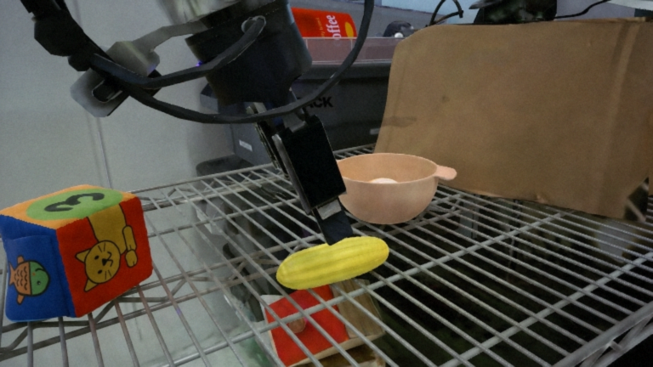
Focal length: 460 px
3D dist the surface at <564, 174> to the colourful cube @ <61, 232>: 492 mm
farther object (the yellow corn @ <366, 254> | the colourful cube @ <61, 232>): the yellow corn
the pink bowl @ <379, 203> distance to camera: 471 mm
